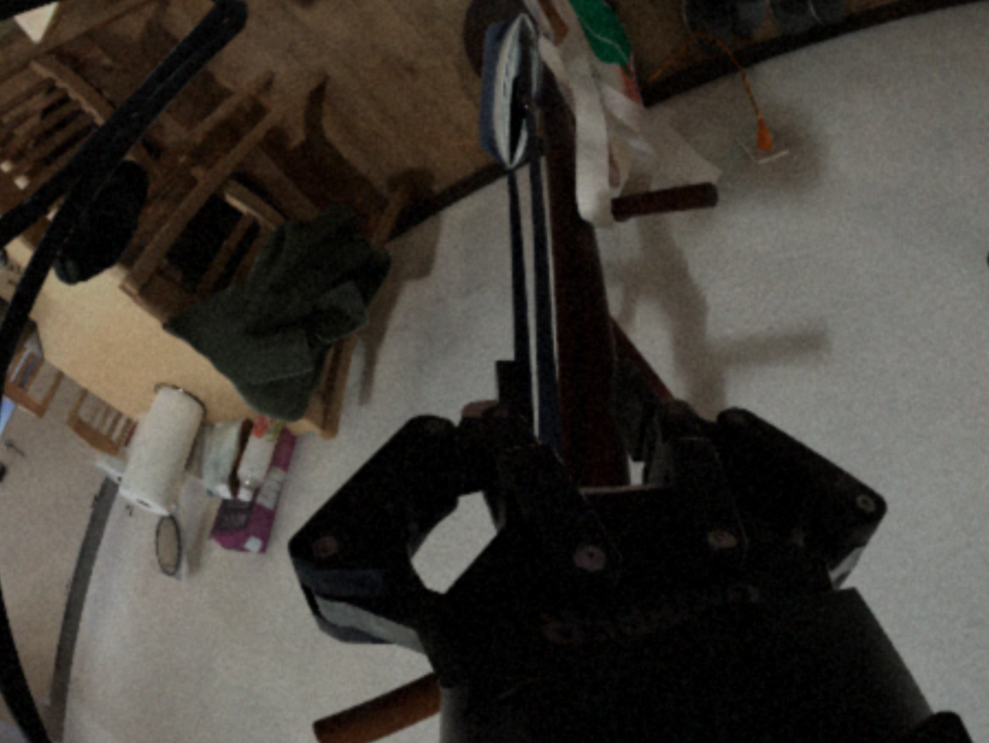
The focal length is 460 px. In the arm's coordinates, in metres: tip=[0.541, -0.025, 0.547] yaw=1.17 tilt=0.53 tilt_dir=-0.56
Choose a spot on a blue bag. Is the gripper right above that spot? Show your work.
Blue bag: pixel (521, 84)
Where the gripper would land: (543, 49)
Gap right in the image ≈ -0.023 m
Gap up in the image ≈ -0.004 m
Image right, in the arm's axes = (cos(yaw), sin(yaw)) = (cos(1.17), sin(1.17)) = (0.390, 0.921)
Image up, in the arm's axes = (-sin(yaw), cos(yaw)) = (-0.921, 0.390)
Move = gap right · image right + gap up · image up = -0.023 · (0.390, 0.921) + (-0.004) · (-0.921, 0.390) = (-0.005, -0.023) m
New position = tip + move = (0.541, -0.025) + (-0.005, -0.023) = (0.536, -0.048) m
Length of the move = √((-0.005)² + (-0.023)²) = 0.024 m
Lined up (within 0.02 m)? 0.024 ≥ 0.02, so no
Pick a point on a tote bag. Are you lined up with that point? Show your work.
Tote bag: pixel (616, 111)
Where the gripper would land: (543, 49)
Gap right in the image ≈ 0.070 m
Gap up in the image ≈ -0.020 m
Image right, in the arm's axes = (cos(yaw), sin(yaw)) = (cos(1.17), sin(1.17)) = (0.390, 0.921)
Image up, in the arm's axes = (-sin(yaw), cos(yaw)) = (-0.921, 0.390)
Move = gap right · image right + gap up · image up = 0.070 · (0.390, 0.921) + (-0.020) · (-0.921, 0.390) = (0.046, 0.057) m
New position = tip + move = (0.541, -0.025) + (0.046, 0.057) = (0.587, 0.032) m
Length of the move = √(0.046² + 0.057²) = 0.073 m
Lined up (within 0.02 m)? 0.073 ≥ 0.02, so no
